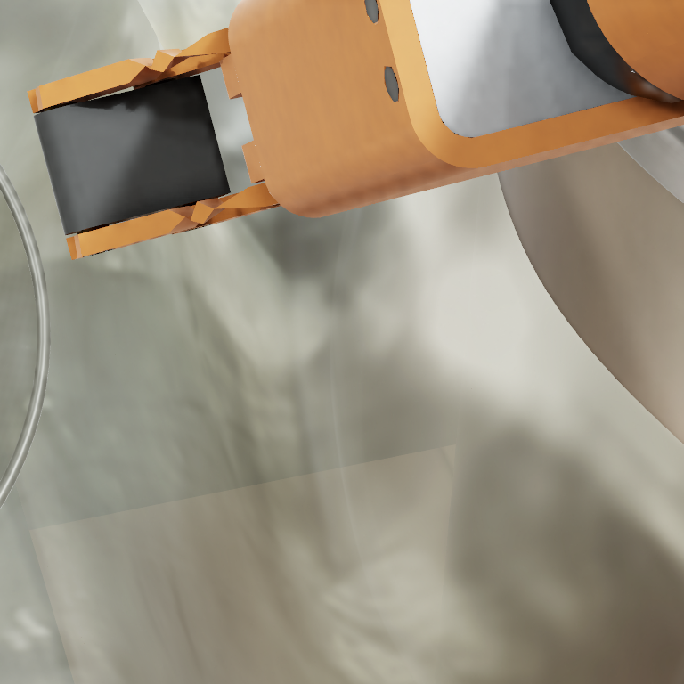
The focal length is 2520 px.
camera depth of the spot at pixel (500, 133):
35 cm.
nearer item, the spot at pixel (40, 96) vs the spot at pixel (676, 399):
The spot at pixel (40, 96).
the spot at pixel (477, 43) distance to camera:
35 cm.
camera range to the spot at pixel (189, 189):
45 cm.
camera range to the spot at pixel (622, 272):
86 cm.
